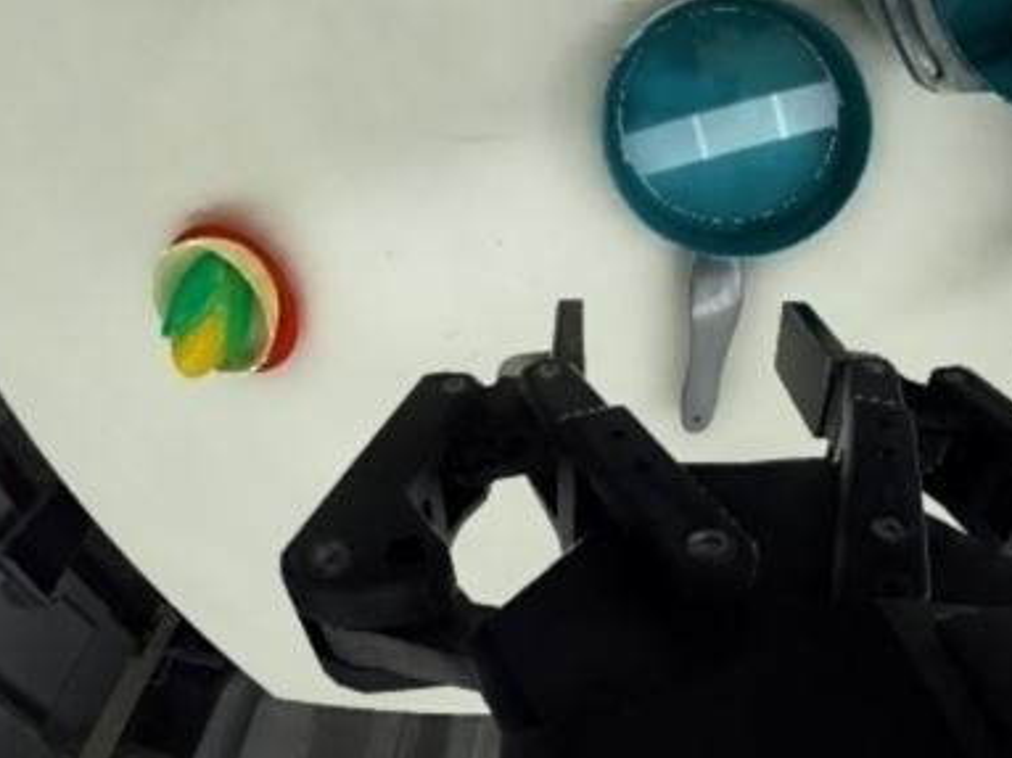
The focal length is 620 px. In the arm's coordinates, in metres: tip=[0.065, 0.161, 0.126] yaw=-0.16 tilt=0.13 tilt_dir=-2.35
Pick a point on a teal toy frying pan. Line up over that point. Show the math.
Teal toy frying pan: at (770, 120)
Going straight down, the gripper lands at: (657, 187)
Error right in the picture ~ 0.049 m
Error up in the picture ~ 0.035 m
Picture right, in the arm's axes = (cos(yaw), sin(yaw)) = (cos(-0.16), sin(-0.16)) = (0.987, -0.159)
Picture up, in the arm's axes = (-sin(yaw), cos(yaw)) = (0.159, 0.987)
Move = error right * picture right + error up * picture up = 0.049 * (0.987, -0.159) + 0.035 * (0.159, 0.987) = (0.054, 0.027) m
Target = tip + move = (0.065, 0.161) + (0.054, 0.027) = (0.119, 0.188) m
Distance to move = sqrt(0.054**2 + 0.027**2) = 0.060 m
Lined up already (within 0.02 m)? 0.060 >= 0.02, so no
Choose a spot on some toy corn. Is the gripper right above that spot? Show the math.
Toy corn: at (204, 328)
Going straight down, the gripper lands at: (657, 187)
Error right in the picture ~ -0.225 m
Error up in the picture ~ -0.060 m
Picture right, in the arm's axes = (cos(yaw), sin(yaw)) = (cos(-0.16), sin(-0.16)) = (0.987, -0.159)
Picture up, in the arm's axes = (-sin(yaw), cos(yaw)) = (0.159, 0.987)
Move = error right * picture right + error up * picture up = -0.225 * (0.987, -0.159) + (-0.060) * (0.159, 0.987) = (-0.232, -0.023) m
Target = tip + move = (0.065, 0.161) + (-0.232, -0.023) = (-0.167, 0.138) m
Distance to move = sqrt((-0.232)**2 + (-0.023)**2) = 0.233 m
Lined up (within 0.02 m)? 0.233 >= 0.02, so no
